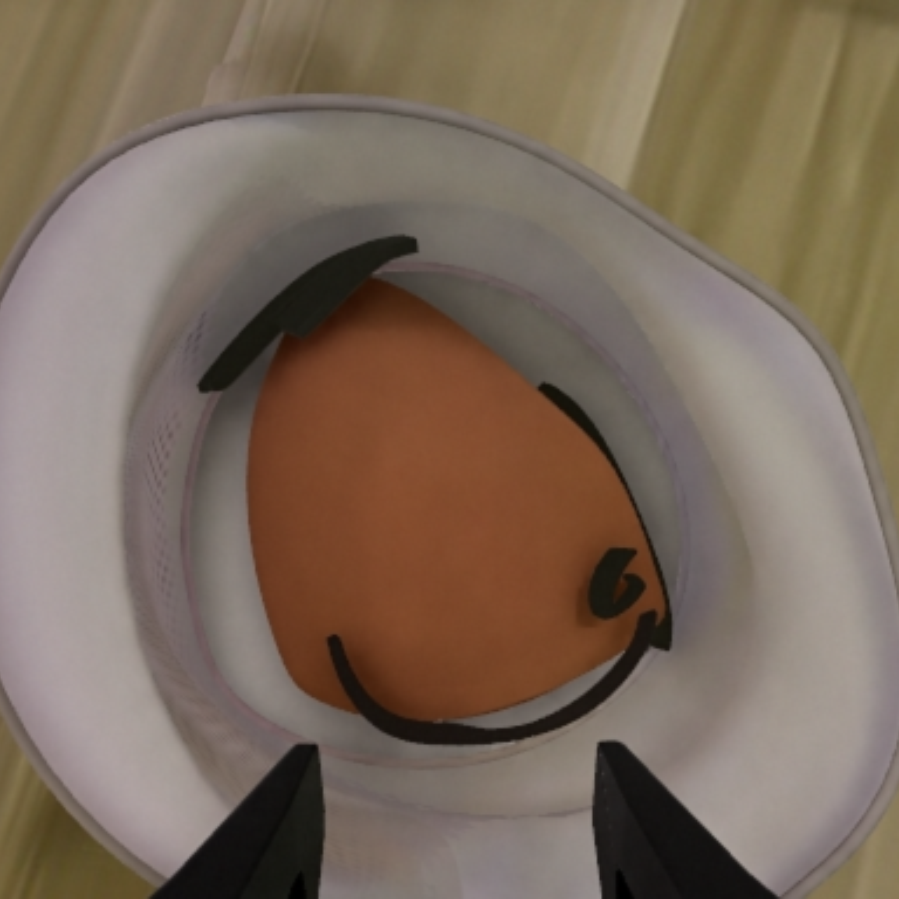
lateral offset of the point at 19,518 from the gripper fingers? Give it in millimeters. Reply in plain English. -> With respect to the gripper tips, the lateral displacement of the point at 19,518 is 87 mm left.
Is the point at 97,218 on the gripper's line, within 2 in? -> No
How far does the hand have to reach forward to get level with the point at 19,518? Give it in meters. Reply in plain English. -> Depth-wise, along the approach, the point at 19,518 lies in front of the fingers by 0.063 m.
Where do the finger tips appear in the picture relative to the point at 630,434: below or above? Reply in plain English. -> The finger tips appear below the point at 630,434 in the picture.
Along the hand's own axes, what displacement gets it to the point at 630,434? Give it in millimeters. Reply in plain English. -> Measured from the fingertips in the gripper's frame, the point at 630,434 lies 61 mm right, 21 mm down and 176 mm forward.
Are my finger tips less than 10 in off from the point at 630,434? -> Yes
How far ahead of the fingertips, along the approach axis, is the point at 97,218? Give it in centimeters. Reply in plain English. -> For the fingertips to be even with the point at 97,218, the arm must advance 8.6 cm.
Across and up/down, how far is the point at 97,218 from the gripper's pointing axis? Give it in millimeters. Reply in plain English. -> To center the point at 97,218 on the tool axis, the gripper moves 71 mm left and 61 mm up.
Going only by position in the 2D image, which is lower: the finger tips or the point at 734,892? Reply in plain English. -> In the 2D image, the point at 734,892 appears lower than the finger tips.
